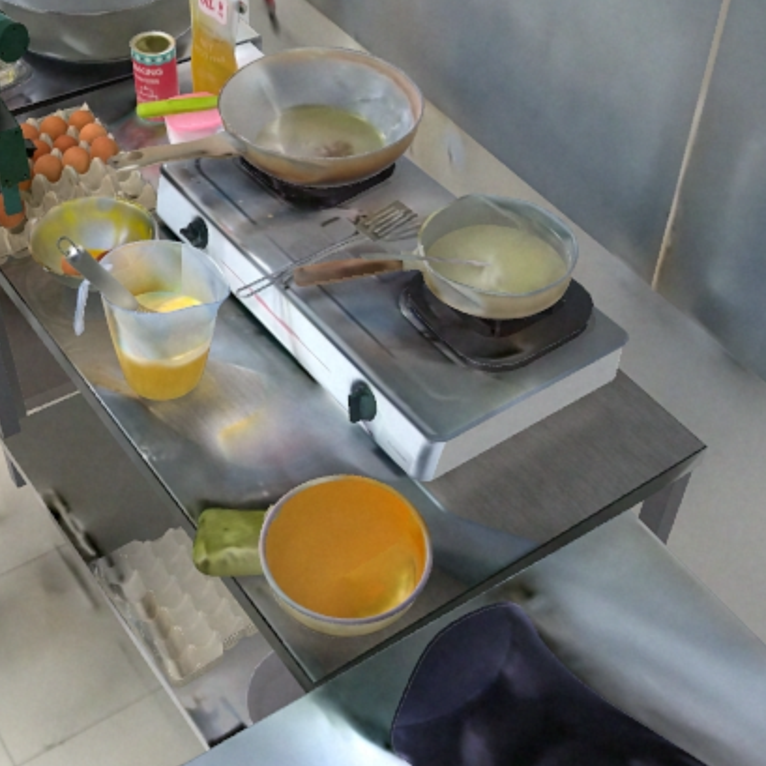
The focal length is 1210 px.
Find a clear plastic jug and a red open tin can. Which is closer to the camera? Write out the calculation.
Clear plastic jug: at (162, 281), depth ~ 165.8 cm
Red open tin can: at (162, 55), depth ~ 199.4 cm
Compare the depths: 165.8 < 199.4
Closer: clear plastic jug
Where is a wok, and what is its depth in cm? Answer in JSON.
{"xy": [373, 122], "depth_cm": 188.2}
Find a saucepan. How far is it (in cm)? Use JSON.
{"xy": [544, 272], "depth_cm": 158.2}
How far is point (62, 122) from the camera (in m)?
1.99
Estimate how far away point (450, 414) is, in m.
1.49
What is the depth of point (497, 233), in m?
1.64
